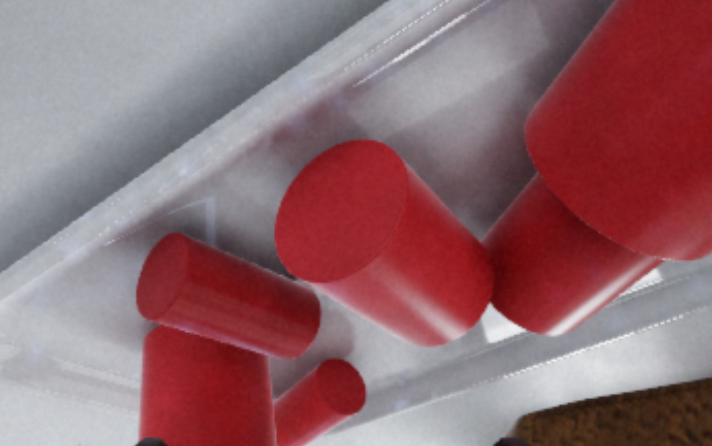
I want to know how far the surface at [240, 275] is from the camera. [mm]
Maybe 148 mm.

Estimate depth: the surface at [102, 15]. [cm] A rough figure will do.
10 cm, roughly.

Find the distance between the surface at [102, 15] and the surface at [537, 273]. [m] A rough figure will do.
Approximately 0.11 m.

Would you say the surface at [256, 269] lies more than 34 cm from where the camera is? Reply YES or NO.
NO

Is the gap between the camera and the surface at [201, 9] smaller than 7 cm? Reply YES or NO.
NO

